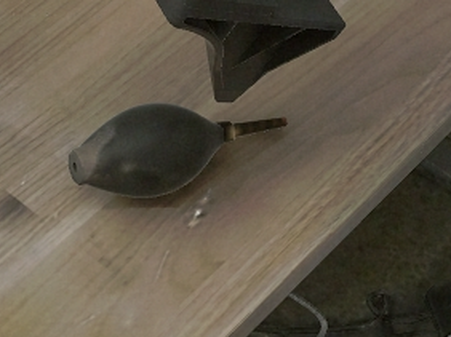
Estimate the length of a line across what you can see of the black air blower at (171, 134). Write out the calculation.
Real span ~ 4.8 cm
Edges: (152, 102), (195, 175)
Apparent span = sqrt((195 - 152)**2 + (175 - 102)**2) = 85 px
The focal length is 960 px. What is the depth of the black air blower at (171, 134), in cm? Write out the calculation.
Distance = focal length * real span / apparent span = 960 * 4.8 / 85 = 54.2 cm
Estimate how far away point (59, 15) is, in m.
0.655
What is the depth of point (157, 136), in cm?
52.1
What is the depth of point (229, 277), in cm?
52.7
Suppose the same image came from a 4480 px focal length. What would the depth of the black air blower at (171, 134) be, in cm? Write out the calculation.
Distance = focal length * real span / apparent span = 4480 * 4.8 / 85 = 253.0 cm
